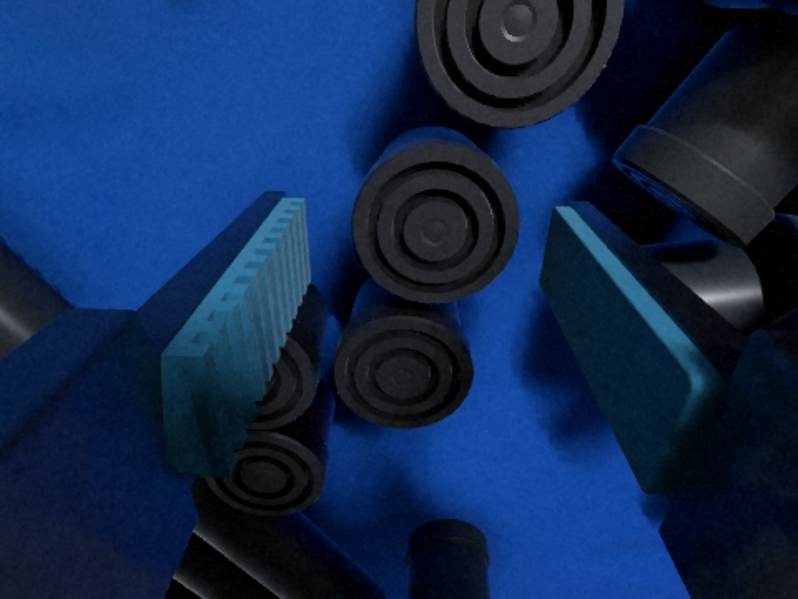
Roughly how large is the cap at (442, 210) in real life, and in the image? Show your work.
Physical span ≈ 3.2 cm
Edge pixels: (380, 284), (489, 156)
Span in pixels = √((489 − 380)² + (284 − 156)²) = 168 px
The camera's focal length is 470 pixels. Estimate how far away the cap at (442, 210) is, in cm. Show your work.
Depth = focal length × physical span ÷ span in pixels = 470 × 3.2 ÷ 168 = 9.0 cm
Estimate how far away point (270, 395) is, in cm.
11.5
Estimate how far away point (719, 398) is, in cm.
4.3
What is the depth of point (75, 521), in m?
0.032
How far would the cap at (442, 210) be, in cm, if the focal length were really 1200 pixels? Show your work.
Depth = focal length × physical span ÷ span in pixels = 1200 × 3.2 ÷ 168 = 22.9 cm
